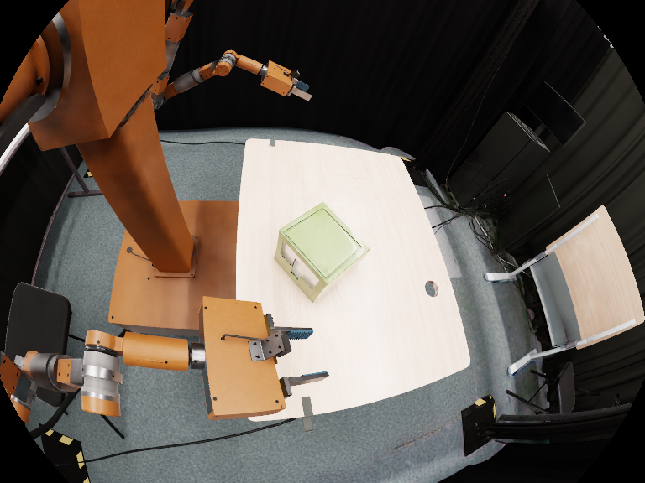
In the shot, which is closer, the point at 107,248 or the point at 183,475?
the point at 183,475

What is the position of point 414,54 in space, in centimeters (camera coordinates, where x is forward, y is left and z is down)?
(124.9, -64.4, -130.8)

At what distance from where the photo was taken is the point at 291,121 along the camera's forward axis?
1.75 meters

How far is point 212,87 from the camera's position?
1319 millimetres

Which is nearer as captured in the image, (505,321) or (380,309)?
(380,309)

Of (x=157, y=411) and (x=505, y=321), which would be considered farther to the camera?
(x=505, y=321)

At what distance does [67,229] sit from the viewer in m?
0.91

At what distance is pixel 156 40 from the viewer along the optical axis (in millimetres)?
264

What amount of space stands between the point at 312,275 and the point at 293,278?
81mm

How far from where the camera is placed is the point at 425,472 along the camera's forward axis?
787 mm

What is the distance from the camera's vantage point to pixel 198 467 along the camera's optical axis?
0.61 m

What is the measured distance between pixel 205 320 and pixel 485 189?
1979 millimetres

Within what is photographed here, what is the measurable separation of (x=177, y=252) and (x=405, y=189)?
2.604 feet

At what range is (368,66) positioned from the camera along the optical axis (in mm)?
1357

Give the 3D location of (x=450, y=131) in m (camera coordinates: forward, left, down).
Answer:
(1.554, -0.992, -0.856)

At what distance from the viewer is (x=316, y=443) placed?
32.02 inches

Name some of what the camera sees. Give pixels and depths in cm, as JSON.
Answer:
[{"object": "green box", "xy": [326, 245], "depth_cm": 45.8}]

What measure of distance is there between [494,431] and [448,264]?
4.000 feet
